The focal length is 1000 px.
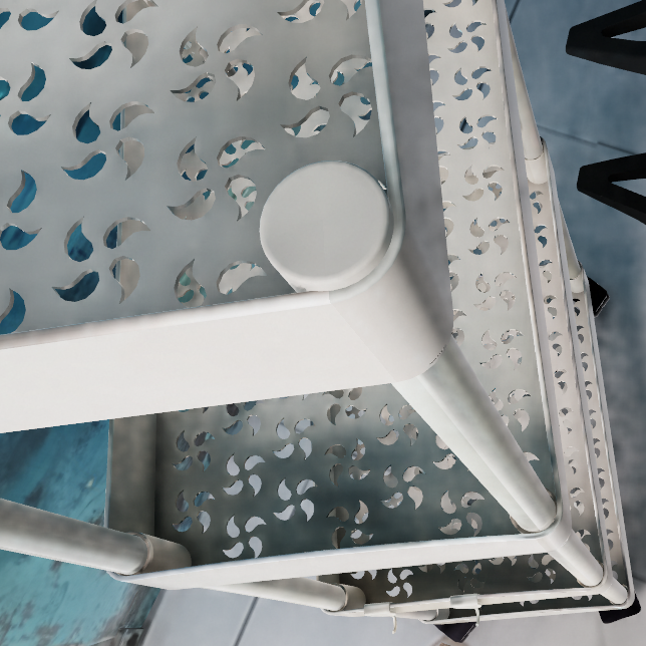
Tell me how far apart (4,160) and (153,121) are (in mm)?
35

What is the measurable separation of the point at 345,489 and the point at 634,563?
1.913ft

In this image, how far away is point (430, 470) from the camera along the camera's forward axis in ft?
1.410

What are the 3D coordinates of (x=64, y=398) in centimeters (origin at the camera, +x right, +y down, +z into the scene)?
(-4.5, 1.3, 17.9)

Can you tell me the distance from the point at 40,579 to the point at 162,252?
2.239ft

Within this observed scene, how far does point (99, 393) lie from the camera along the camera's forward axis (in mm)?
177

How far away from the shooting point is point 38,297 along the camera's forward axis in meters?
0.205

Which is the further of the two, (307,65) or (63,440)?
(63,440)

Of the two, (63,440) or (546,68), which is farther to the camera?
(546,68)

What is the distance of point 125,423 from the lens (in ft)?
1.473

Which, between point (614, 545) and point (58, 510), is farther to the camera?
point (614, 545)

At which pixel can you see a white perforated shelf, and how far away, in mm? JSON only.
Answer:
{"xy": [361, 268], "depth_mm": 137}

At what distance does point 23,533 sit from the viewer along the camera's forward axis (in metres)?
0.339

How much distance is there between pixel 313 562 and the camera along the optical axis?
40.1 cm

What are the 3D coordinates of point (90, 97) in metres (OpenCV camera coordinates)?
(-0.050, -0.049, 0.220)

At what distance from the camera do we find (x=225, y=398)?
0.601 ft

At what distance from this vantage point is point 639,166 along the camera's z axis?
48.6 centimetres

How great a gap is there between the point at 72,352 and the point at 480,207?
1.092 feet
